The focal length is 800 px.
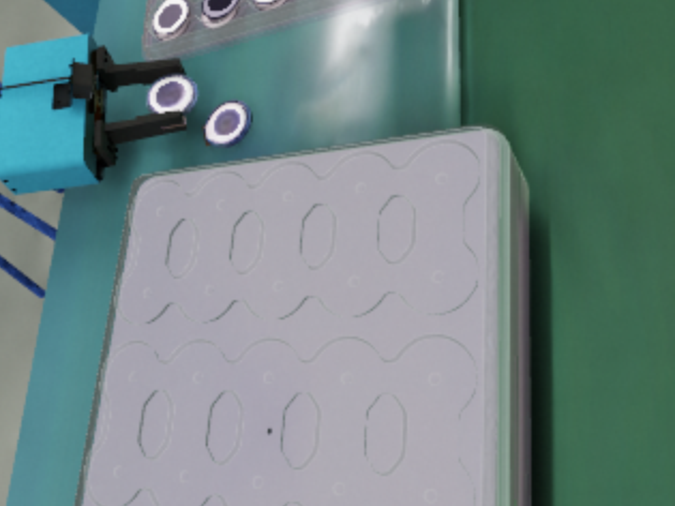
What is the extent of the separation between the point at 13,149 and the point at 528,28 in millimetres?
448

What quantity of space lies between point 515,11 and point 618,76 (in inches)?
4.20

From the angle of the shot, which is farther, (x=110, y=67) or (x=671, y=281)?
(x=110, y=67)

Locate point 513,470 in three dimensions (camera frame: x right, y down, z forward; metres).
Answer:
(0.102, 0.128, 0.485)

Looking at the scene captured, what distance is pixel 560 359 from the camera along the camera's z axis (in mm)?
563

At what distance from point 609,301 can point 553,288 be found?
0.04 metres

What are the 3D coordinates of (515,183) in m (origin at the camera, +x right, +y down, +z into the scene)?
(0.119, -0.047, 0.558)

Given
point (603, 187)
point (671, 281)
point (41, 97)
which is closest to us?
point (671, 281)

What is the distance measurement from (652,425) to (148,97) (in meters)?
0.48

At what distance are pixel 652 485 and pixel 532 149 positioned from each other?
0.25 m

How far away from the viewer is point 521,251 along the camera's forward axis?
55.6 cm

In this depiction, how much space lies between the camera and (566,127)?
2.038 feet

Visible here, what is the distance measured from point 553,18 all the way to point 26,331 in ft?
4.82

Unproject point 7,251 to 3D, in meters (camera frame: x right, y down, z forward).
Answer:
(-0.813, -0.003, 1.888)

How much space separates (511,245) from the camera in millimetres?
526

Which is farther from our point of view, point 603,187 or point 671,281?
point 603,187

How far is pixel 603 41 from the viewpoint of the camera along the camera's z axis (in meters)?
0.64

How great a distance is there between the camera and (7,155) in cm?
67.8

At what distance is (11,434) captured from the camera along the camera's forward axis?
5.515 ft

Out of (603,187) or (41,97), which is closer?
(603,187)

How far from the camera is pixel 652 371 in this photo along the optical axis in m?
0.54

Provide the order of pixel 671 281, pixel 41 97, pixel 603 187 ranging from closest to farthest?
1. pixel 671 281
2. pixel 603 187
3. pixel 41 97

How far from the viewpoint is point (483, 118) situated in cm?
65.2
